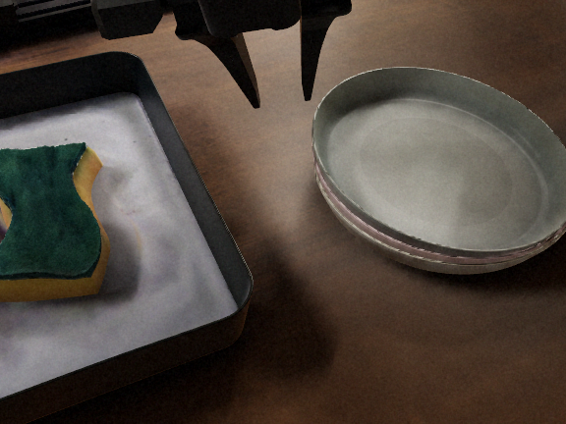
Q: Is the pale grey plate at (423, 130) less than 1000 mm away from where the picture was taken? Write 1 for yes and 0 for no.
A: 1
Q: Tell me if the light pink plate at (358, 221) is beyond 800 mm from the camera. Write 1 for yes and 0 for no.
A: 0
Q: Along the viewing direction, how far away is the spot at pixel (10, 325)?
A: 351 mm
